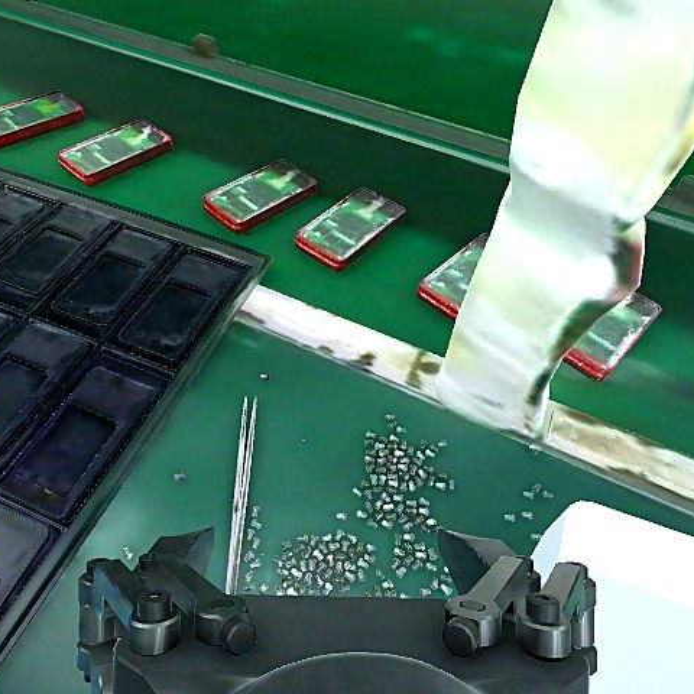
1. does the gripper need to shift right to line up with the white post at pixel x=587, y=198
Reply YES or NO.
YES
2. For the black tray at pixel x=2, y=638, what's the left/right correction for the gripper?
Something like 17.6 cm left.
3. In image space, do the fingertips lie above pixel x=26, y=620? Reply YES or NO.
YES.
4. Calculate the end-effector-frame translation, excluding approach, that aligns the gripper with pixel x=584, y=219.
You'd go 13.2 cm right and 14.1 cm up.
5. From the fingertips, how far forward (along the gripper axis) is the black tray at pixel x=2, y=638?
Roughly 8.5 cm ahead of the tips.
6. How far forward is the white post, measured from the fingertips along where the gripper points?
Around 3.8 cm forward.
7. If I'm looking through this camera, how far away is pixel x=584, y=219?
It's roughly 27.5 cm from the lens.
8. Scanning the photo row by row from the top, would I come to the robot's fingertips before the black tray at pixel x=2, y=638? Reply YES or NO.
YES.
